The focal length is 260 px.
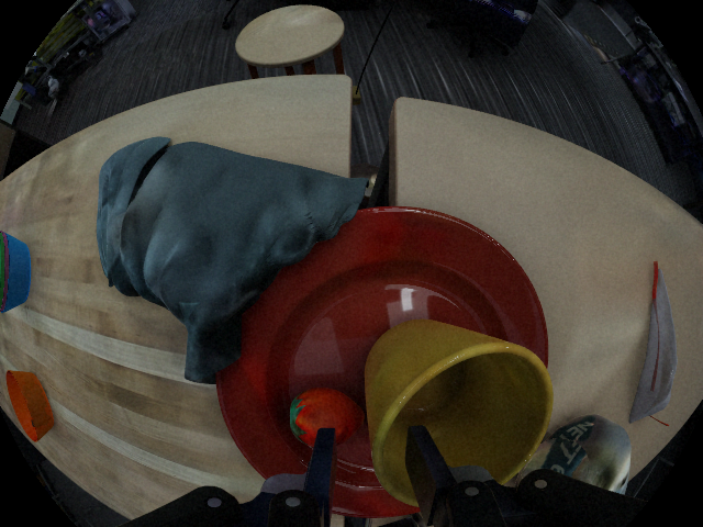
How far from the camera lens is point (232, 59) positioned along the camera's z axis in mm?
1207

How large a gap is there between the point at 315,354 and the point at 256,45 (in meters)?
0.83

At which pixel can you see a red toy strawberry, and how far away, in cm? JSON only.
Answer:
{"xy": [347, 413], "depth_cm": 14.6}

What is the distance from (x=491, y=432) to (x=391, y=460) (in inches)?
2.48

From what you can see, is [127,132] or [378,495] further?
[127,132]

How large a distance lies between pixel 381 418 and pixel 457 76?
1.78m

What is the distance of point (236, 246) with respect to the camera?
147 millimetres

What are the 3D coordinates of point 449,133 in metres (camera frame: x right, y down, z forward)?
(0.086, -0.114, 0.199)

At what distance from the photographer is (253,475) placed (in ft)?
0.58

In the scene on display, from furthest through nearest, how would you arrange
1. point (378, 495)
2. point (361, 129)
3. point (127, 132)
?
point (361, 129) > point (127, 132) > point (378, 495)

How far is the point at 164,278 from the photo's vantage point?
0.13 meters

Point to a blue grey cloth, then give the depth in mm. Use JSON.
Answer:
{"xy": [169, 228], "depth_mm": 147}

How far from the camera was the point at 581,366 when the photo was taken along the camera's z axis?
0.19 metres

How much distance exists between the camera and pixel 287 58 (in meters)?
0.54

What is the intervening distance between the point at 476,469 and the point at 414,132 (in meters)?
0.23

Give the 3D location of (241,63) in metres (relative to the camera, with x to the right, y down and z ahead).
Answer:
(-0.692, -1.257, 1.205)

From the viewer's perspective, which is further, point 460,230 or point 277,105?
point 277,105

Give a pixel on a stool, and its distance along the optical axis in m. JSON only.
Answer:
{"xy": [297, 24], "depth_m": 0.552}

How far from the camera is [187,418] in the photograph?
17.8 cm

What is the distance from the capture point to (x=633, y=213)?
204 millimetres
